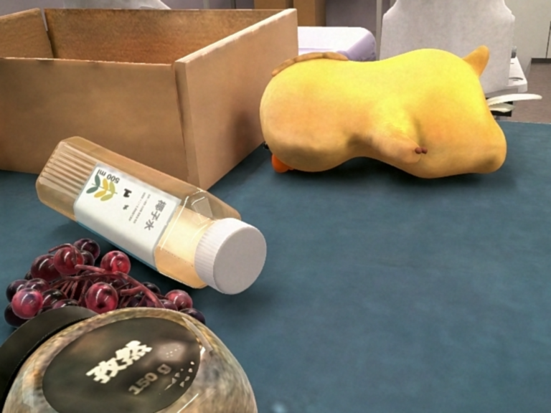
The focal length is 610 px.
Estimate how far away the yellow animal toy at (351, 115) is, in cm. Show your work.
Physical size ≈ 21.1 cm
Opposite edges: (260, 119), (512, 109)
Apparent size = sqrt((512 - 260)^2 + (119 - 109)^2) = 252 px
Distance = focal length * physical size / apparent size = 610 * 21.1 / 252 = 51.1 cm
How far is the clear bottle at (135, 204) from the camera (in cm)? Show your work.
Physical size ≈ 5.6 cm
Opposite edges: (115, 245), (154, 169)
Apparent size = sqrt((154 - 115)^2 + (245 - 169)^2) = 85 px
Distance = focal length * physical size / apparent size = 610 * 5.6 / 85 = 40.2 cm
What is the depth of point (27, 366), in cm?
22.4
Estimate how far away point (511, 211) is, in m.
0.465
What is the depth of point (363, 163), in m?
0.567
